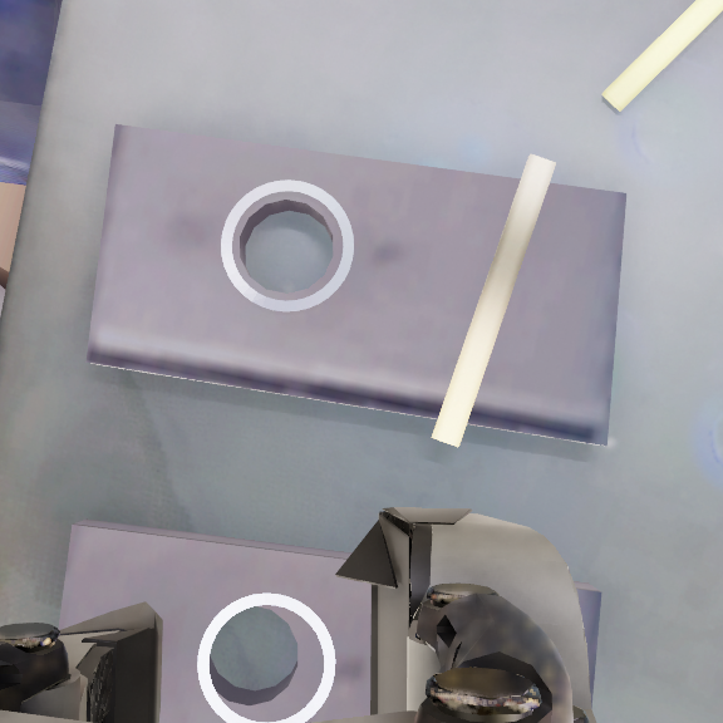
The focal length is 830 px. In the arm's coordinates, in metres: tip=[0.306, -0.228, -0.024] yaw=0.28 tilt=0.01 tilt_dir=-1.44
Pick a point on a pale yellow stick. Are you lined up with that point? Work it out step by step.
Pale yellow stick: at (688, 28)
Spot straight below the gripper: (278, 630)
Gap right in the image: about 0.086 m
Gap up in the image: about 0.126 m
Image right, in the arm's axes = (cos(yaw), sin(yaw)) = (cos(0.28), sin(0.28)) = (0.961, 0.276)
Image up, in the arm's axes = (-sin(yaw), cos(yaw)) = (-0.276, 0.961)
Move = gap right * image right + gap up * image up = 0.086 * (0.961, 0.276) + 0.126 * (-0.276, 0.961) = (0.048, 0.145) m
New position = tip + move = (0.306, -0.228) + (0.048, 0.145) = (0.354, -0.083) m
Distance to move = sqrt(0.048^2 + 0.145^2) = 0.153 m
Lined up (within 0.02 m)? 0.153 >= 0.02, so no
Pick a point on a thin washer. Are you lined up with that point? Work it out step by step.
Thin washer: at (259, 298)
Spot straight below the gripper: (278, 630)
Gap right in the image: about -0.003 m
Gap up in the image: about 0.066 m
Image right, in the arm's axes = (cos(yaw), sin(yaw)) = (cos(0.28), sin(0.28)) = (0.961, 0.276)
Image up, in the arm's axes = (-sin(yaw), cos(yaw)) = (-0.276, 0.961)
Move = gap right * image right + gap up * image up = -0.003 * (0.961, 0.276) + 0.066 * (-0.276, 0.961) = (-0.021, 0.063) m
New position = tip + move = (0.306, -0.228) + (-0.021, 0.063) = (0.285, -0.165) m
Distance to move = sqrt((-0.021)^2 + 0.063^2) = 0.066 m
Lined up (within 0.02 m)? 0.066 >= 0.02, so no
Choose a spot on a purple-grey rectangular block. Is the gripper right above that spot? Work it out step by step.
Purple-grey rectangular block: at (151, 284)
Spot straight below the gripper: (278, 630)
Gap right in the image: about -0.025 m
Gap up in the image: about 0.070 m
Image right, in the arm's axes = (cos(yaw), sin(yaw)) = (cos(0.28), sin(0.28)) = (0.961, 0.276)
Image up, in the arm's axes = (-sin(yaw), cos(yaw)) = (-0.276, 0.961)
Move = gap right * image right + gap up * image up = -0.025 * (0.961, 0.276) + 0.070 * (-0.276, 0.961) = (-0.043, 0.060) m
New position = tip + move = (0.306, -0.228) + (-0.043, 0.060) = (0.263, -0.168) m
Distance to move = sqrt((-0.043)^2 + 0.060^2) = 0.074 m
Lined up (within 0.02 m)? 0.074 >= 0.02, so no
